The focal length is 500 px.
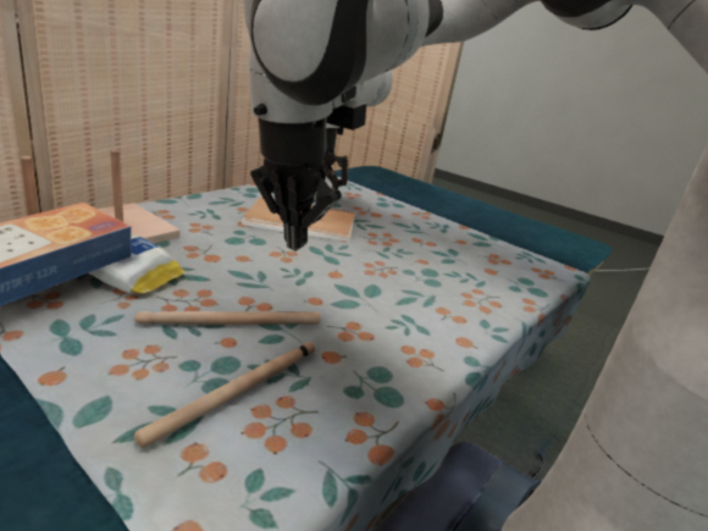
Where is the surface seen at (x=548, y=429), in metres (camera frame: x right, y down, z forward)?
(0.655, 0.553, 1.711)

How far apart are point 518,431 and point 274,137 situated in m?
1.474

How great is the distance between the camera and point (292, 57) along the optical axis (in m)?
0.365

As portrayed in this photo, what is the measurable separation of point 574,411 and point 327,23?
181.4 centimetres

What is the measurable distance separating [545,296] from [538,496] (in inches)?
21.80

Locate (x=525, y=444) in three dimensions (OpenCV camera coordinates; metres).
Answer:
(0.548, 0.576, 1.621)

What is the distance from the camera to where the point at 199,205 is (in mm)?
1007

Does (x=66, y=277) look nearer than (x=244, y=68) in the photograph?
Yes

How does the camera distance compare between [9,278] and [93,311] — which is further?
[93,311]

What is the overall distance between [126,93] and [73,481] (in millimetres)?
872

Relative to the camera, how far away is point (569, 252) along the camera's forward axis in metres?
1.105

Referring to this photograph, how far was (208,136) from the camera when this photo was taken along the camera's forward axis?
4.155ft

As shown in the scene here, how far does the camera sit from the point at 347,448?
0.484 metres

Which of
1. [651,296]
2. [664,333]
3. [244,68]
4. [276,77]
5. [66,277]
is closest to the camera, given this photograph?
[664,333]

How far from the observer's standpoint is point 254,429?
0.486 m

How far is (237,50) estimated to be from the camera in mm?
1256

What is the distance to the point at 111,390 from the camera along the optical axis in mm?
500

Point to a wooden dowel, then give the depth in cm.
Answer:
(208, 315), 62.6 cm
